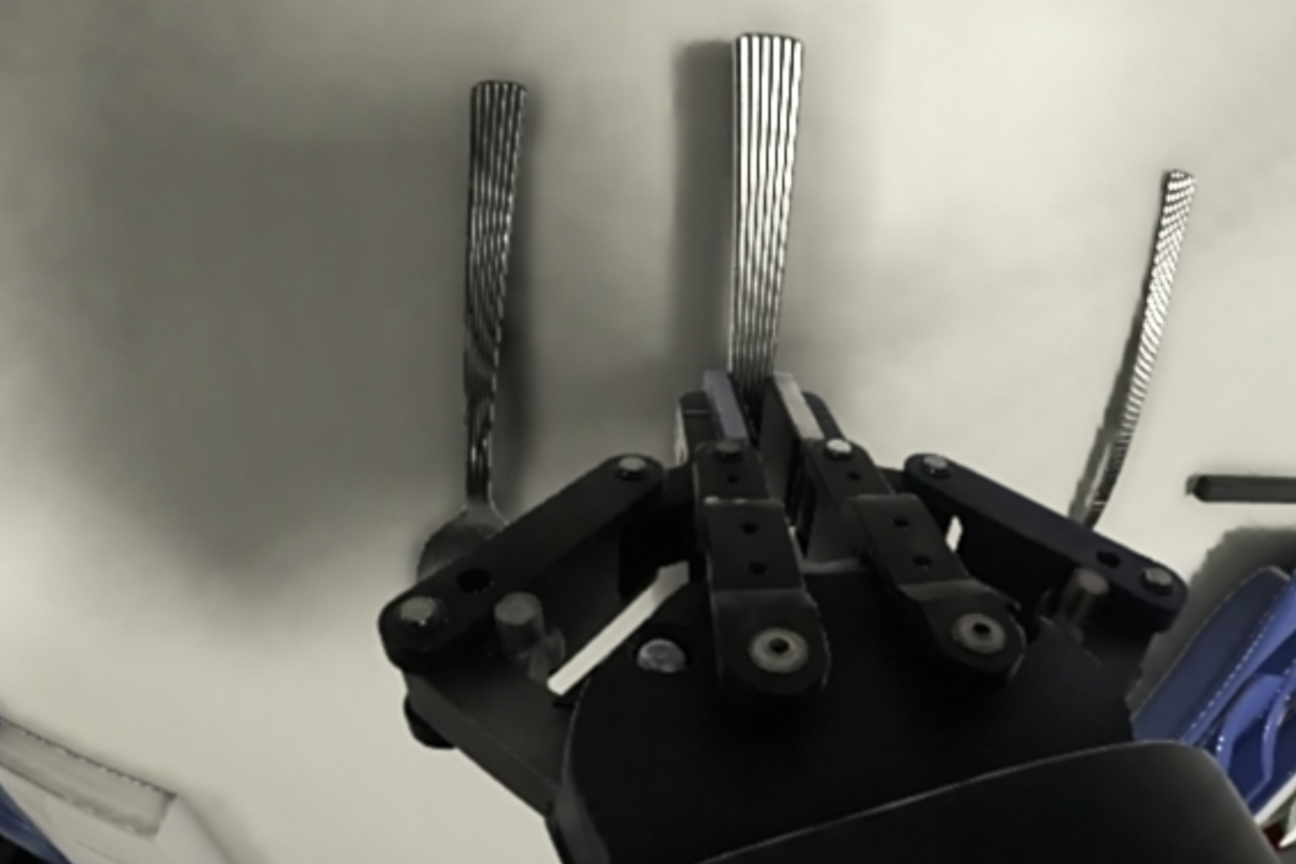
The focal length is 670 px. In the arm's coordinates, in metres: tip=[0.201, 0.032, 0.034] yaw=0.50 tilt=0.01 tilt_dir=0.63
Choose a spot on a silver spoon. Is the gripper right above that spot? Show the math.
Silver spoon: at (492, 177)
Spot straight below the gripper: (735, 381)
Offset right in the picture ≈ -0.063 m
Offset up in the picture ≈ 0.055 m
Picture right, in the arm's axes = (cos(yaw), sin(yaw)) = (cos(0.50), sin(0.50)) = (0.878, 0.479)
Picture up, in the arm's axes = (-sin(yaw), cos(yaw)) = (-0.479, 0.878)
Move = offset right * picture right + offset up * picture up = -0.063 * (0.878, 0.479) + 0.055 * (-0.479, 0.878) = (-0.082, 0.018) m
Target = tip + move = (0.201, 0.032) + (-0.082, 0.018) = (0.119, 0.050) m
Distance to move = sqrt((-0.082)^2 + 0.018^2) = 0.084 m
Lined up (within 0.02 m)? 0.084 >= 0.02, so no
